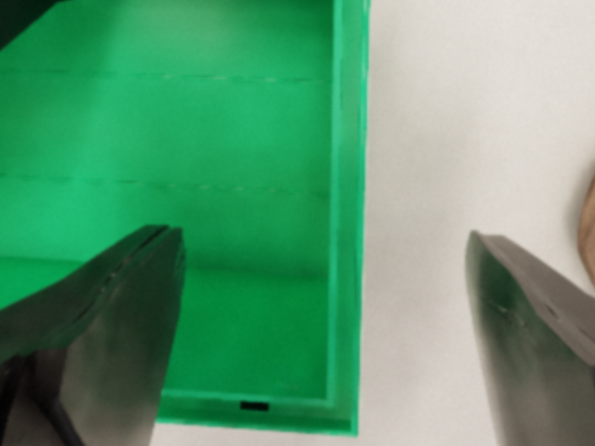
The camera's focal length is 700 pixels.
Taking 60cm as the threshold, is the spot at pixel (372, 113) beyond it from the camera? No
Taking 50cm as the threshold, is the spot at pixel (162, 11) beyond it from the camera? No
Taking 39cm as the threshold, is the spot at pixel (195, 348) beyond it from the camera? No
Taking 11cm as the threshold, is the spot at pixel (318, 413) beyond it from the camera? Yes
